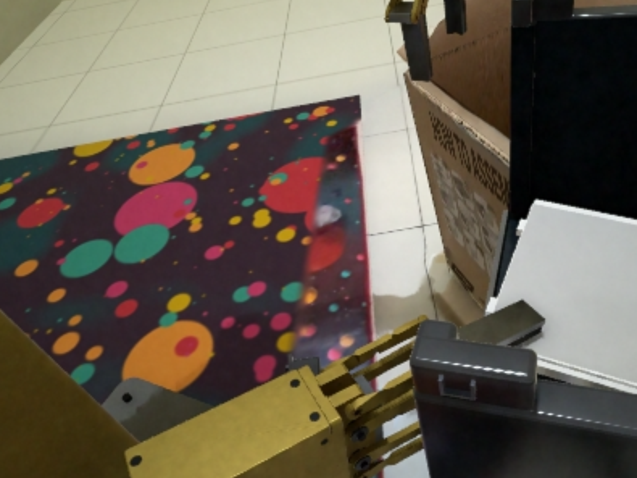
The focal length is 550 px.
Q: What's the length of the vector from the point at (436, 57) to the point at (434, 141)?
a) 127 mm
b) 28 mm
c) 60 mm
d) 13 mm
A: a
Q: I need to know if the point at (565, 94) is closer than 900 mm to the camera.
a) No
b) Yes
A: b
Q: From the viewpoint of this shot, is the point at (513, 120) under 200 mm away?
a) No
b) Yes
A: a
